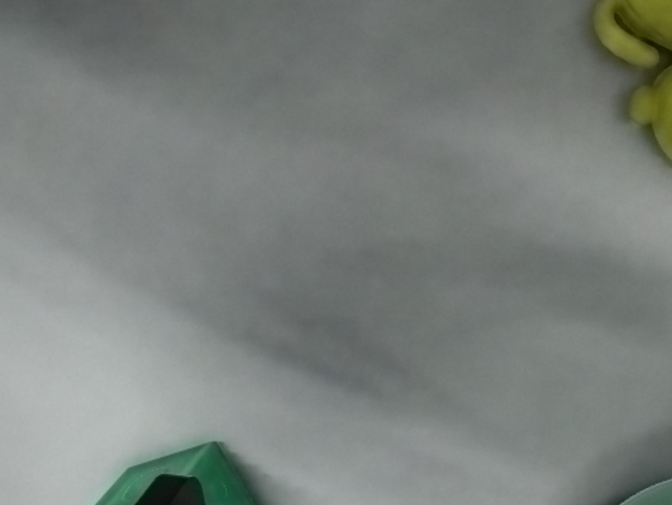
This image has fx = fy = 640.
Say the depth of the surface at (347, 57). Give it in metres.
approximately 0.230 m
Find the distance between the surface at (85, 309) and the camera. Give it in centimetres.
approximately 27.5 cm
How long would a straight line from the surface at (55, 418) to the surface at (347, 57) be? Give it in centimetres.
approximately 21.9 cm
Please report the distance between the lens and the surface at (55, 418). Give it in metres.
approximately 0.292 m
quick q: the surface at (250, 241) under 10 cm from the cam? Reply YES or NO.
NO
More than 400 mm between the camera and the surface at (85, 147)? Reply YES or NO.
NO
